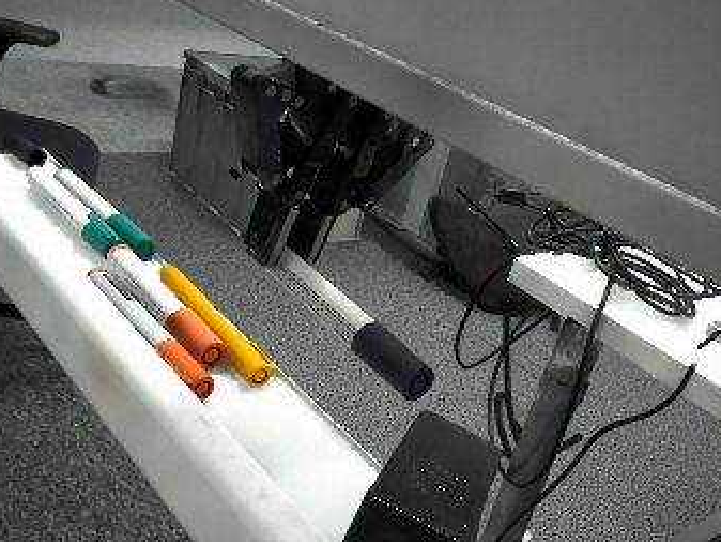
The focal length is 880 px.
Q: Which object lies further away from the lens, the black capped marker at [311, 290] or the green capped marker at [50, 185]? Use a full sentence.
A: Of the black capped marker at [311, 290] and the green capped marker at [50, 185], the one farther from the camera is the green capped marker.
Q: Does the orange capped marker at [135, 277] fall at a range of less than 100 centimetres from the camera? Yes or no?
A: Yes
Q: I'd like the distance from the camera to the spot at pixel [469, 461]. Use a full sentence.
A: Measured from the camera, the spot at pixel [469, 461] is 44.4 centimetres away.
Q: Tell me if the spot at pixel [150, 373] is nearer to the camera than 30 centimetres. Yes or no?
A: No
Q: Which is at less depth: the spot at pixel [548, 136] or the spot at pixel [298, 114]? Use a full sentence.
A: Of the two, the spot at pixel [548, 136] and the spot at pixel [298, 114], the one nearest the camera is the spot at pixel [548, 136].
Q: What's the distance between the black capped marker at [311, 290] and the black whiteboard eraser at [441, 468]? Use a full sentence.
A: In the real scene, the black capped marker at [311, 290] and the black whiteboard eraser at [441, 468] are separated by 11.0 centimetres, point to point.
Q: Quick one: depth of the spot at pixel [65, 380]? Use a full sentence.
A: Seen from the camera, the spot at pixel [65, 380] lies at a depth of 180.4 centimetres.
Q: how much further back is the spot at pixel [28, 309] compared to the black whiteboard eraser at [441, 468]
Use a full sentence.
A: The spot at pixel [28, 309] sits deeper in the scene than the black whiteboard eraser at [441, 468], by 15.3 centimetres.
